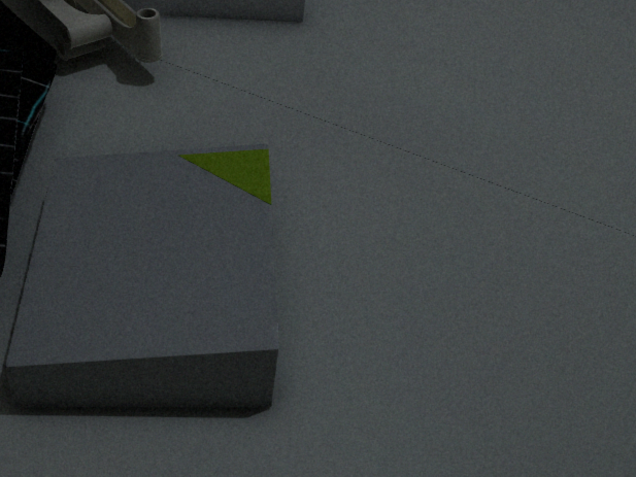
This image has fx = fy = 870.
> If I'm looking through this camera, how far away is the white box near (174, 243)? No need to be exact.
16 inches
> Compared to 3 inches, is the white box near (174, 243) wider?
Yes
